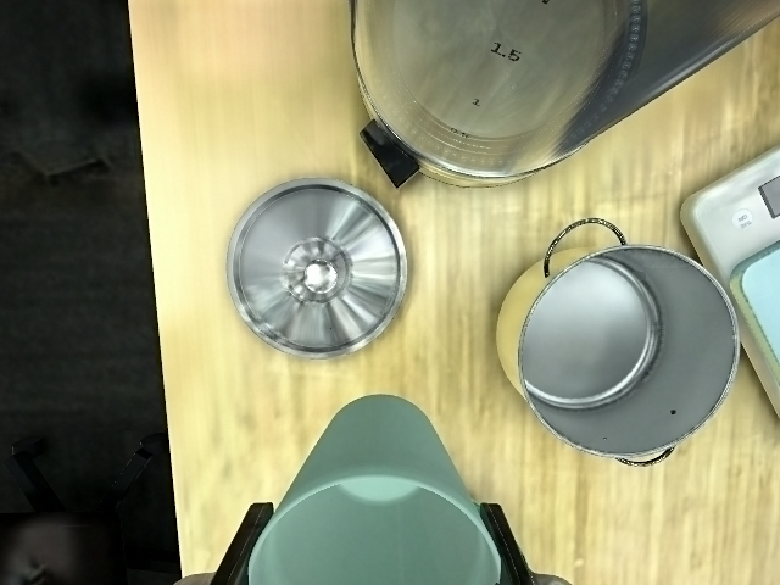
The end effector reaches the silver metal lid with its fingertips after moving 0.045 meters to the left, 0.095 meters up and 0.117 meters forward.
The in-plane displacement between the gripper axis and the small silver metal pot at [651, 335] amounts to 0.183 meters to the right and 0.036 meters up.
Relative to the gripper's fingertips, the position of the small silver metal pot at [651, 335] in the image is higher.
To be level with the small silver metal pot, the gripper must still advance 0.124 meters.
